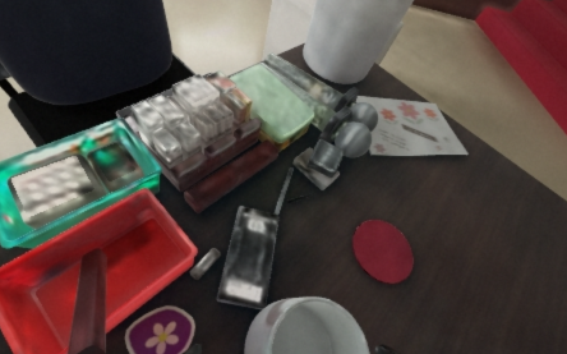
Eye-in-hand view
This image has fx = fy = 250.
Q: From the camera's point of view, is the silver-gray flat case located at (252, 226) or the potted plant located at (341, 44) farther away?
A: potted plant
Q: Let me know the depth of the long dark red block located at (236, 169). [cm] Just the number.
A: 33.1
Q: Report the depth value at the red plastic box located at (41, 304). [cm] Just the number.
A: 21.5
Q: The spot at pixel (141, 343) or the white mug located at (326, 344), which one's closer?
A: spot at pixel (141, 343)
